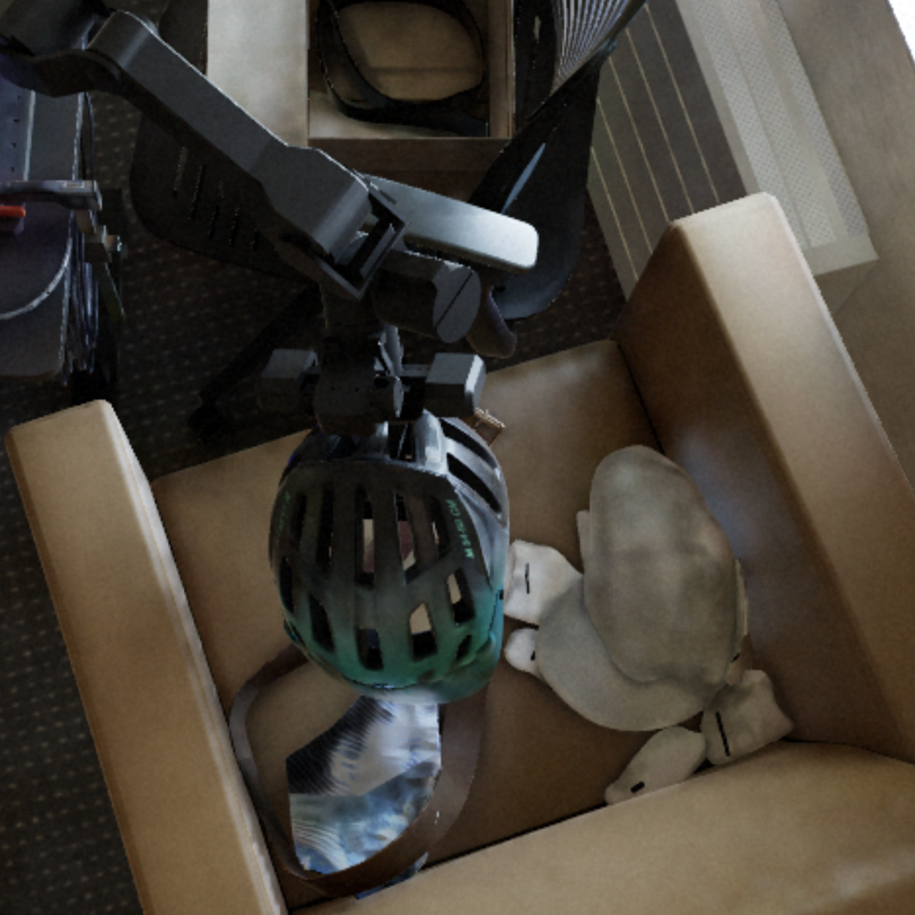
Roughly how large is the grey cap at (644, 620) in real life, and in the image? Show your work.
Actual size ~ 26.2 cm
Endpoints: (606, 726), (695, 482)
Apparent size = sqrt((695 - 606)**2 + (726 - 482)**2) = 260 px
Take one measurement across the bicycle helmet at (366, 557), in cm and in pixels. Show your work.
Actual size ~ 21.4 cm
Endpoints: (268, 557), (506, 557)
Apparent size = 506 - 268 = 238 px
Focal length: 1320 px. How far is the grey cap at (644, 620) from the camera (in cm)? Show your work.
Distance from the camera = focal length * actual size / apparent size = 1320 * 26.2 / 260 = 133.0 cm
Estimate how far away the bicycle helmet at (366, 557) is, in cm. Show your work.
Distance from the camera = focal length * actual size / apparent size = 1320 * 21.4 / 238 = 118.7 cm
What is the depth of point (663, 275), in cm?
131.5
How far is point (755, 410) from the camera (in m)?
1.219
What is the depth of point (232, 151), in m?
0.954
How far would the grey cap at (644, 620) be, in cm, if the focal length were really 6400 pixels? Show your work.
Distance from the camera = focal length * actual size / apparent size = 6400 * 26.2 / 260 = 644.9 cm
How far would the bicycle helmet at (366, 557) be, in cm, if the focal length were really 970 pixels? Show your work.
Distance from the camera = focal length * actual size / apparent size = 970 * 21.4 / 238 = 87.2 cm
